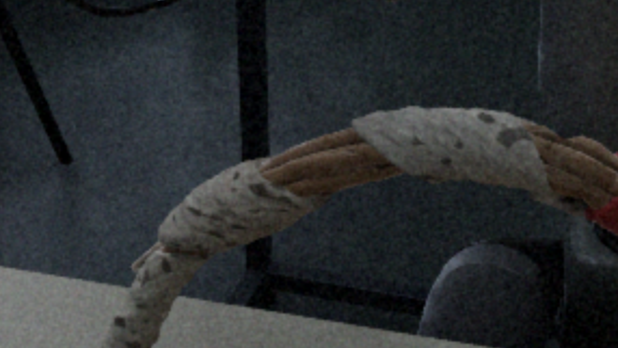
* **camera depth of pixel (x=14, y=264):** 194.5 cm
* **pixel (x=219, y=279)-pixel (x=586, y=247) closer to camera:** pixel (x=586, y=247)
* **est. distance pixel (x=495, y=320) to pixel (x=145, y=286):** 51.1 cm
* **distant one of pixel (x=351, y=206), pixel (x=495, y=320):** pixel (x=351, y=206)
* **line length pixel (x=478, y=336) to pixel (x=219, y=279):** 125.1 cm
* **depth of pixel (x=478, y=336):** 68.2 cm
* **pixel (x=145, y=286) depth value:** 20.9 cm
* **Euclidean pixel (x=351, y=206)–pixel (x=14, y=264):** 73.4 cm
